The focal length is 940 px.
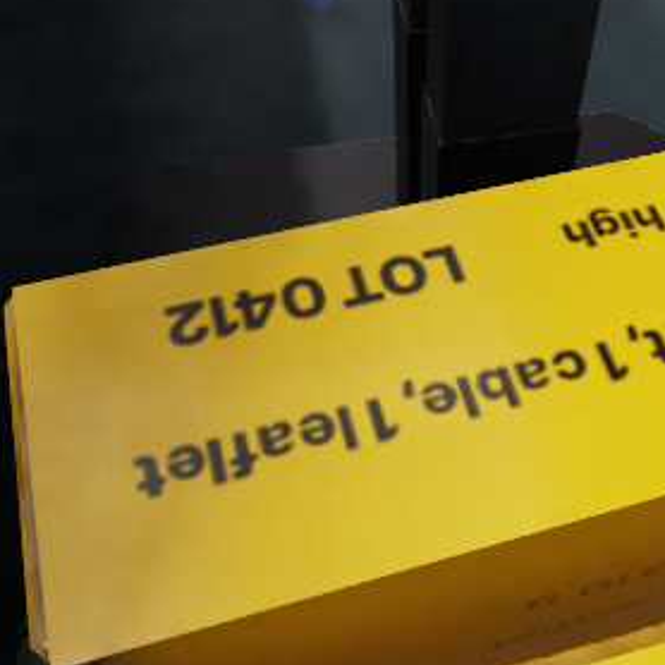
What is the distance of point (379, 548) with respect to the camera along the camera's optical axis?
10.0cm

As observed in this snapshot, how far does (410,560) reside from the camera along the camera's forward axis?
9.9 centimetres

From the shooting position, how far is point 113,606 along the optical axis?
9.9 cm

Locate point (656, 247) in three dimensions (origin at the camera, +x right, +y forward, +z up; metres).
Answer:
(0.043, 0.119, 0.011)

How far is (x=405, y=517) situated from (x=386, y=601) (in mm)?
11

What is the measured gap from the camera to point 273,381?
0.11 meters

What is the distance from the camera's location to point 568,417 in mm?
107

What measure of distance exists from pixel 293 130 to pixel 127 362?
128.9 cm

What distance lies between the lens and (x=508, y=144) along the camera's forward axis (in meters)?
0.51

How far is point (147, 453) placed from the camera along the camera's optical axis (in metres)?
0.11

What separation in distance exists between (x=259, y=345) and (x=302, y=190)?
867mm

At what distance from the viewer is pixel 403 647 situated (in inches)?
4.81

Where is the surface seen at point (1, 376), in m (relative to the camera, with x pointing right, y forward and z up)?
(-0.382, 1.161, -0.054)

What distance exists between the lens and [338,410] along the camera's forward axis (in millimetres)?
109

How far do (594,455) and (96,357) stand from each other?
5.9 centimetres

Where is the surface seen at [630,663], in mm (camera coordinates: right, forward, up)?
(30, 90, -33)

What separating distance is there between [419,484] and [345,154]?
2.998 feet
